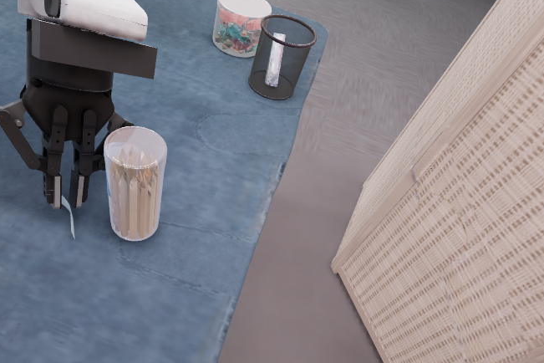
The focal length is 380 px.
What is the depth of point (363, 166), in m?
1.77
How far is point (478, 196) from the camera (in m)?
0.82
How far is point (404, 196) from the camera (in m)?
1.02
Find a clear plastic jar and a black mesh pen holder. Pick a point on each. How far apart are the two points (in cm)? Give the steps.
Clear plastic jar: pixel (229, 38), depth ≈ 66.9 cm
Black mesh pen holder: pixel (275, 63), depth ≈ 59.1 cm
Difference in the image plane ≈ 10.6 cm
Depth difference = 66.9 - 59.1 = 7.8 cm
Total distance = sqrt(difference in the image plane^2 + depth difference^2) = sqrt(10.6^2 + 7.8^2) = 13.2 cm
